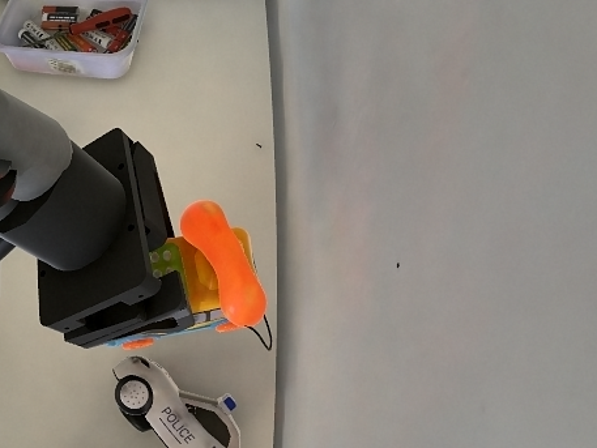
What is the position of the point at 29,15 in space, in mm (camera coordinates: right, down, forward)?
(-339, -281, 497)

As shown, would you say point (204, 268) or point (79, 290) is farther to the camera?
point (204, 268)

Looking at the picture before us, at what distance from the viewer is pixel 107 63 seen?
1.531 ft

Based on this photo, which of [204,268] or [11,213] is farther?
[204,268]

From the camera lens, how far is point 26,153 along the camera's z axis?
0.139 metres

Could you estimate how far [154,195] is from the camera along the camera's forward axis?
0.802 feet

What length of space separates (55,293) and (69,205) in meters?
0.054

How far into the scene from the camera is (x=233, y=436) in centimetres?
35.2

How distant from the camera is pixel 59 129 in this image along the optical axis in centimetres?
16.8

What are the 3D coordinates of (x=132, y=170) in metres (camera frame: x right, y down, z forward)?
(-0.085, -0.028, 0.230)

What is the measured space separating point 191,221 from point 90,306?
0.305 ft

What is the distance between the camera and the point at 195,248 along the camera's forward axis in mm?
287

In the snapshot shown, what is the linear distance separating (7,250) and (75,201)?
6.5cm

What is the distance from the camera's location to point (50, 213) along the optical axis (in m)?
0.172

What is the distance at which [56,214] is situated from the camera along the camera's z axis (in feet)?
0.573

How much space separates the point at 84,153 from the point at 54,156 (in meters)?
0.035

